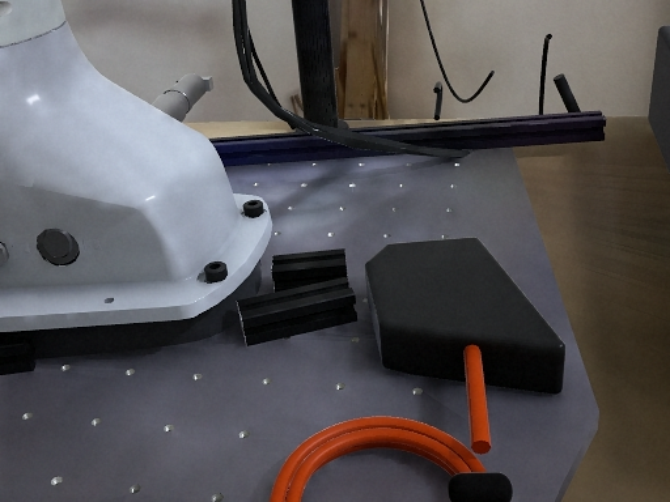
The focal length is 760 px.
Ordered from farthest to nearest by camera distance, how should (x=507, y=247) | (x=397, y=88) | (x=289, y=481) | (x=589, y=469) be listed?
(x=397, y=88) > (x=507, y=247) > (x=589, y=469) > (x=289, y=481)

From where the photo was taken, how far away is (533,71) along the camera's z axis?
130.6cm

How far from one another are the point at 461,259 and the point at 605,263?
0.120m

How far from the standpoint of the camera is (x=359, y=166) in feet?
2.099

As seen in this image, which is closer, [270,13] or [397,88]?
[270,13]

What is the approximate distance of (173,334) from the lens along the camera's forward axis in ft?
1.443

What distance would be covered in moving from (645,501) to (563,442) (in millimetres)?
41

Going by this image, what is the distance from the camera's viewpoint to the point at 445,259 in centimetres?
44.0

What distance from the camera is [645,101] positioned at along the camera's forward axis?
1.201 metres

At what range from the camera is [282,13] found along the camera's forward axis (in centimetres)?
137.3

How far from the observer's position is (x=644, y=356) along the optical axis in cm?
41.4

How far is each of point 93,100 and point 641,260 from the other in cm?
35.4

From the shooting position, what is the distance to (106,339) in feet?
1.438

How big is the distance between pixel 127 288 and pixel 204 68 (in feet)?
2.988

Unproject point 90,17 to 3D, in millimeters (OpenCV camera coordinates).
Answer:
(-350, -335, 1094)

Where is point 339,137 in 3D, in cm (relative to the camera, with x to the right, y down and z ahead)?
(0.3, -8.4, 56.6)

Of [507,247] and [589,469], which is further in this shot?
[507,247]
